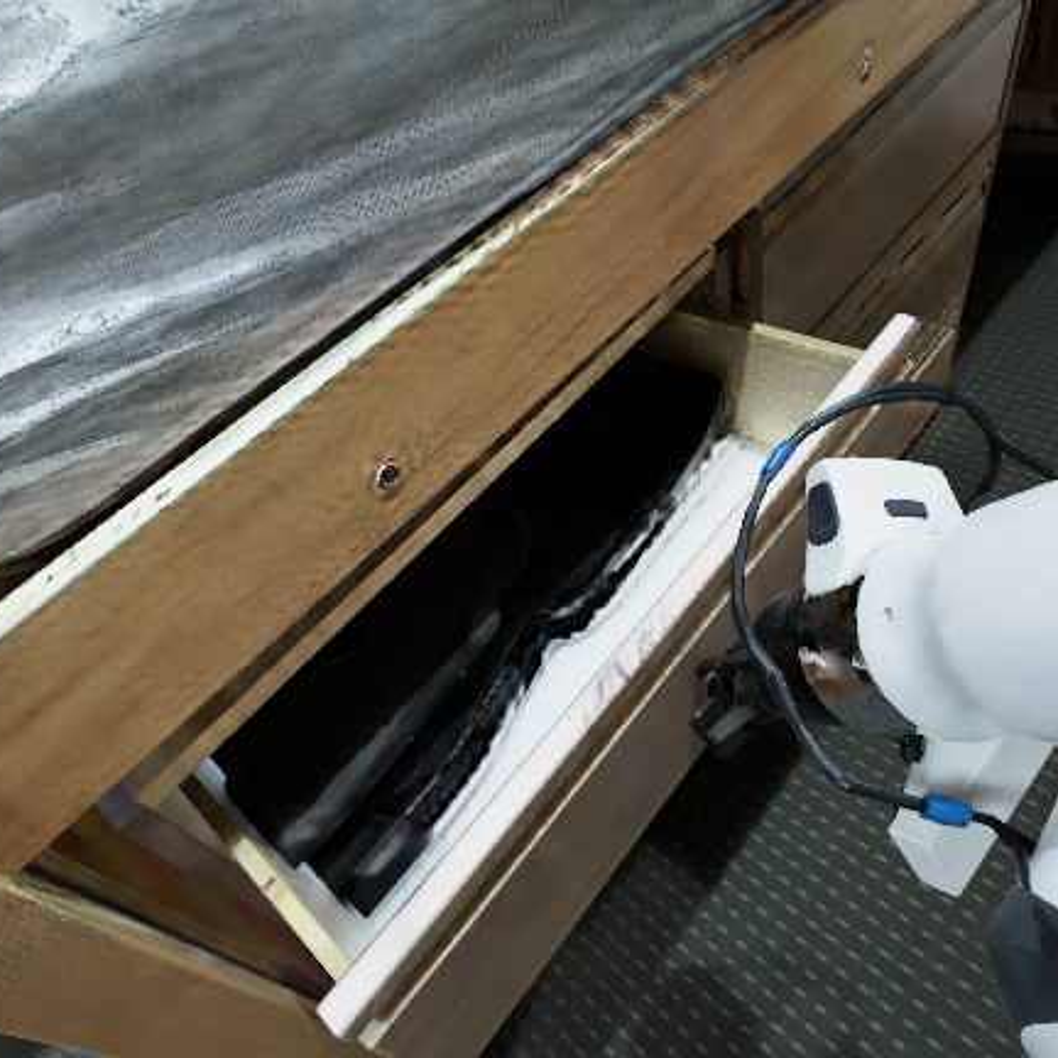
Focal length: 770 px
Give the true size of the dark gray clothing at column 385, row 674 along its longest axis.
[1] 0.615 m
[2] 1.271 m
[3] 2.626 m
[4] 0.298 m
4
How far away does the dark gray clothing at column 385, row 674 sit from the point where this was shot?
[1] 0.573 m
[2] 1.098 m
1
